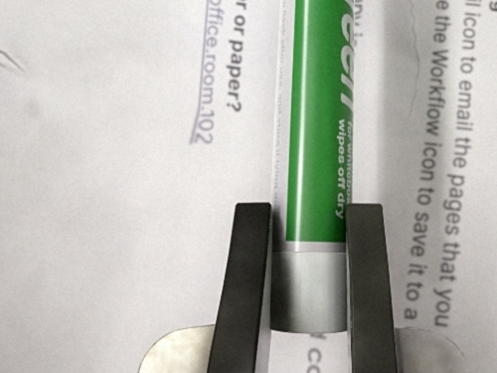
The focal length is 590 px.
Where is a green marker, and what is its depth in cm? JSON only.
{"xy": [312, 276], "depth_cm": 11.2}
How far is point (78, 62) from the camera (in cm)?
17.8
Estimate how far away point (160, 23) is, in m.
0.181
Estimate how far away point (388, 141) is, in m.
0.173
